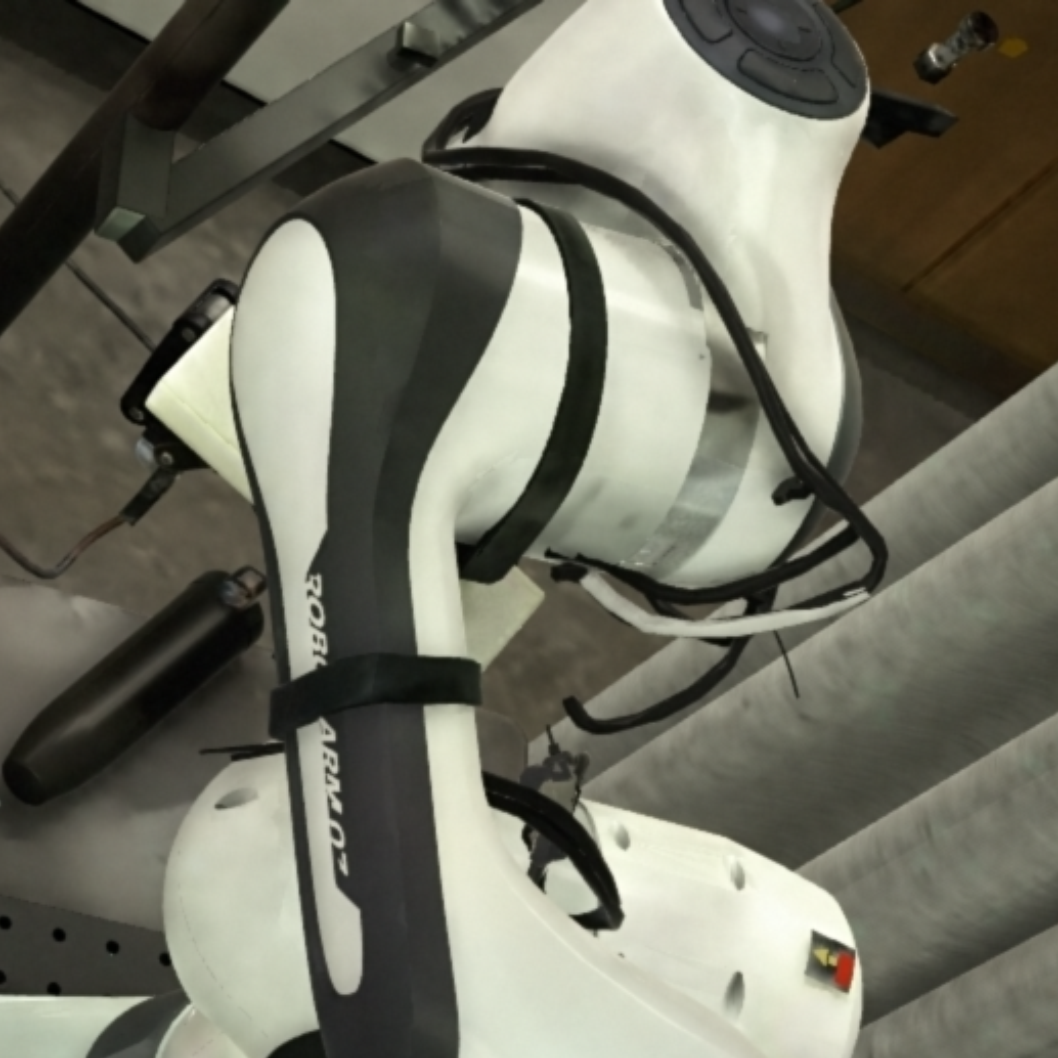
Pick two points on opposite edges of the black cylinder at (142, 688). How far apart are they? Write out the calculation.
Real size ≈ 3.9 cm
Edge pixels: (110, 651), (167, 718)
Apparent size = √((167 − 110)² + (718 − 651)²) = 88 px
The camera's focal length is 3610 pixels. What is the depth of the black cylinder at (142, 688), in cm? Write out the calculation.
Distance = focal length × real size ÷ apparent size = 3610 × 3.9 ÷ 88 = 160.0 cm
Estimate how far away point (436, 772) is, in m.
0.94
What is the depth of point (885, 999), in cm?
191.6
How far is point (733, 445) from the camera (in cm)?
100.1
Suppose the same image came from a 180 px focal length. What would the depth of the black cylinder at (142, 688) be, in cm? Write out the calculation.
Distance = focal length × real size ÷ apparent size = 180 × 3.9 ÷ 88 = 8.0 cm
